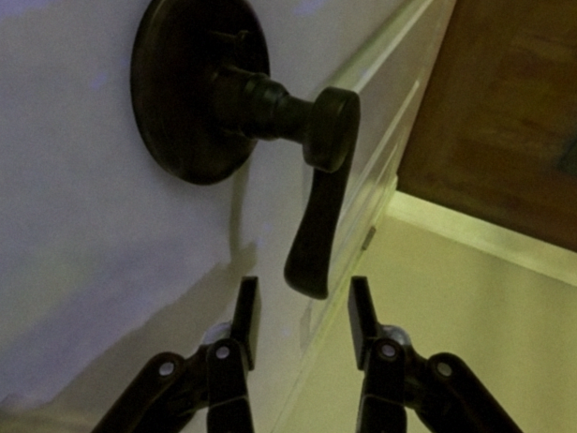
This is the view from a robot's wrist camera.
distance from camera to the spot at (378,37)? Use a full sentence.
Seen from the camera, the spot at (378,37) lies at a depth of 0.294 meters.
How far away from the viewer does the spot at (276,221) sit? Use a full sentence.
The spot at (276,221) appears at a camera distance of 0.210 meters.
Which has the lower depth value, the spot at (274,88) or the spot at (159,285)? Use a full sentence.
In this photo, of the spot at (274,88) and the spot at (159,285), the one closer to the camera is the spot at (274,88).
